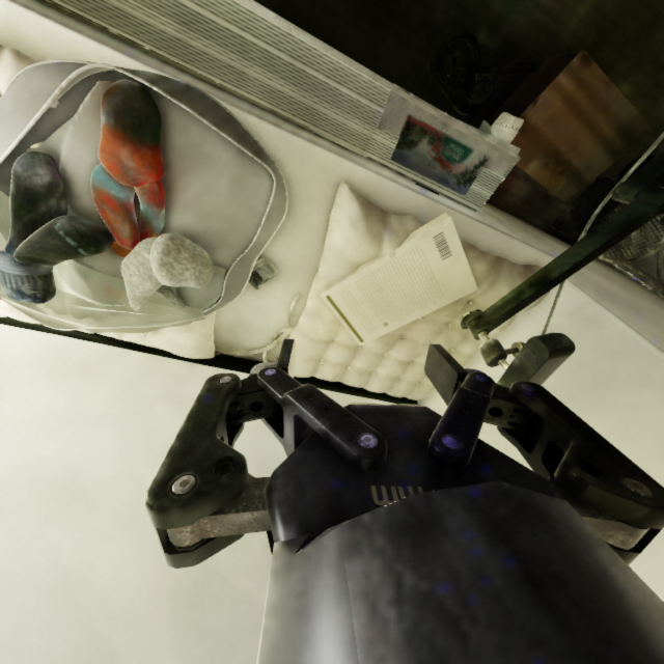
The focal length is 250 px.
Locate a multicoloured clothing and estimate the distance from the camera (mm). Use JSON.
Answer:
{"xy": [142, 154], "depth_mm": 264}

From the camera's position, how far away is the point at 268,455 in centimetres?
48.3

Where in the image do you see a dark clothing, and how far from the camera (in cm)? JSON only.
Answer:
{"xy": [35, 202], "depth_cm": 29.0}

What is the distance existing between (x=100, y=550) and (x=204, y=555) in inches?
17.19

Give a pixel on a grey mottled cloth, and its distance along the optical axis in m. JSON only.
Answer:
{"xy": [169, 252], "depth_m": 0.316}

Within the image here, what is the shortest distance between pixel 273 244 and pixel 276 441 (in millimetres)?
384

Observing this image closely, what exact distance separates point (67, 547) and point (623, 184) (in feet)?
2.673

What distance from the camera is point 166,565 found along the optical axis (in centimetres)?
34.0

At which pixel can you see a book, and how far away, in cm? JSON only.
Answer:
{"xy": [381, 307], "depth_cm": 43.8}

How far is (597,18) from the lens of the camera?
751 millimetres

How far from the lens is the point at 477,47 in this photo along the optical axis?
0.772m

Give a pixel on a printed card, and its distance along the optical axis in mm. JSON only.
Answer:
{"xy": [420, 143], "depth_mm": 514}

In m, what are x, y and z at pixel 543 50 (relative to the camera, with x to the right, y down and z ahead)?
(0.671, -0.895, 0.793)

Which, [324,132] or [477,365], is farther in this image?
[477,365]

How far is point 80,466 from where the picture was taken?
377 millimetres

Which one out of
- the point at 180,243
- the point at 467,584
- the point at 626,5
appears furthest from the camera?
the point at 626,5

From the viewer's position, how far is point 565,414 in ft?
0.321

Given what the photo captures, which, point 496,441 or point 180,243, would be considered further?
point 496,441

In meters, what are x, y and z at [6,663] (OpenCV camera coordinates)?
(-0.333, 0.339, 0.255)

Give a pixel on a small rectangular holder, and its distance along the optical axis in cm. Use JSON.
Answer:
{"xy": [261, 272], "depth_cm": 46.6}

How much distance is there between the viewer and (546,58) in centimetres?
79.6

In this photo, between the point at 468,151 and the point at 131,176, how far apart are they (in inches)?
23.75

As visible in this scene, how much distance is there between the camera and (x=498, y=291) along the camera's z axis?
1.451 feet
